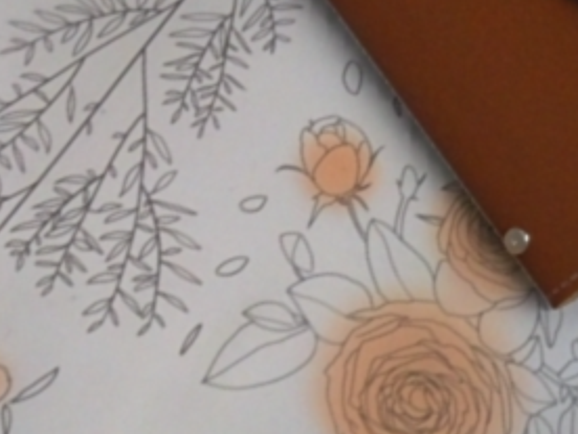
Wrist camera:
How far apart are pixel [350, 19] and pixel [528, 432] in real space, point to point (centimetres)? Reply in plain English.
Approximately 9.8 centimetres.

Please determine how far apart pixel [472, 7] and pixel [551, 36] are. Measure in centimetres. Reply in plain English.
1.8 centimetres or so.

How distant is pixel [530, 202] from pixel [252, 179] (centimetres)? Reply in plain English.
The distance is about 5.9 centimetres.

